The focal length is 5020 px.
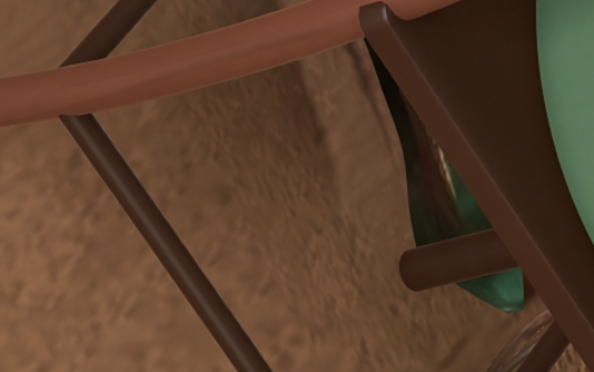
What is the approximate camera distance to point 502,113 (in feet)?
9.203

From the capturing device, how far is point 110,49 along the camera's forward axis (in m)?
2.975

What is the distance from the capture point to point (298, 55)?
2.818m

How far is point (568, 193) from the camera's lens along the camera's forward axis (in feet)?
9.292

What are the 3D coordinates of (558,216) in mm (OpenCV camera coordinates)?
(147, 17, 2823)

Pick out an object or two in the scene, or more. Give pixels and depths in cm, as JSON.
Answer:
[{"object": "wooden chair", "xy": [473, 100], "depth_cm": 279.0}]

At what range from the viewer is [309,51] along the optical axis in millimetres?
2812

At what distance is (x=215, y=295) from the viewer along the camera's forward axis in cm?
299.5

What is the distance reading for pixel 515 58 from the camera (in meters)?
2.822

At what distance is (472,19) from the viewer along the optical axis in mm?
2802

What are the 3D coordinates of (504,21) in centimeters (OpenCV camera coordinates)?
(11.7, -9.2, 282.1)

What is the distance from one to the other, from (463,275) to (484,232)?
0.117 feet
